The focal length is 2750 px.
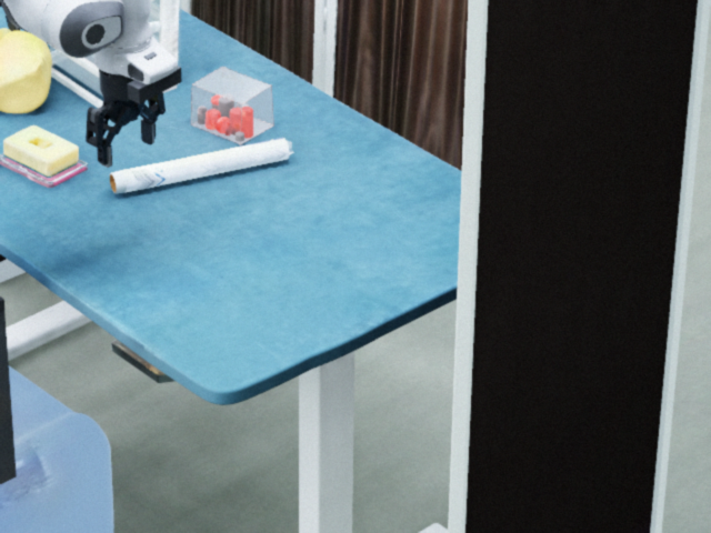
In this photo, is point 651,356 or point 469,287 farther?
point 651,356

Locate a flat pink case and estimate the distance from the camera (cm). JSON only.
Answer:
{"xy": [14, 166], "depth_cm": 448.8}

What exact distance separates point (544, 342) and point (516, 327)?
3.70 inches

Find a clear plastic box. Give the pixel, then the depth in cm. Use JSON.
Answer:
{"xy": [249, 104], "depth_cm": 455.1}

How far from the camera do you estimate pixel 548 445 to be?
3.744m

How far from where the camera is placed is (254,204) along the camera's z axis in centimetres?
441.8

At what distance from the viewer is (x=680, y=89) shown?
3682mm

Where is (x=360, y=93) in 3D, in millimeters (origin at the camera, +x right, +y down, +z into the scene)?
(9, -322, 5110)

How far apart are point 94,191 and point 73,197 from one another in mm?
37

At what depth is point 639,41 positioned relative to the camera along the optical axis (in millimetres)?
3541

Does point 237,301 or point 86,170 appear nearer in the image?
point 237,301

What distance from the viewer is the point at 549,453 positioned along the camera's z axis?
3.755m

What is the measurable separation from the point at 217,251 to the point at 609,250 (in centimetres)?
83.3

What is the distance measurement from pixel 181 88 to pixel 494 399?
1346mm

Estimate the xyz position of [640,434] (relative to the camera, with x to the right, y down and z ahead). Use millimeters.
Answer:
(412, 243, 3971)

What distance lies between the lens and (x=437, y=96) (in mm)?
4995

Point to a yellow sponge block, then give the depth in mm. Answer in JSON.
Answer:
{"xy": [27, 142], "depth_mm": 4486}

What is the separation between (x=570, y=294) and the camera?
363.8 cm

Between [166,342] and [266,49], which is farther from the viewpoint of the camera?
[266,49]

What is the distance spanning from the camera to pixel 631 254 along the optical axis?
12.271 ft
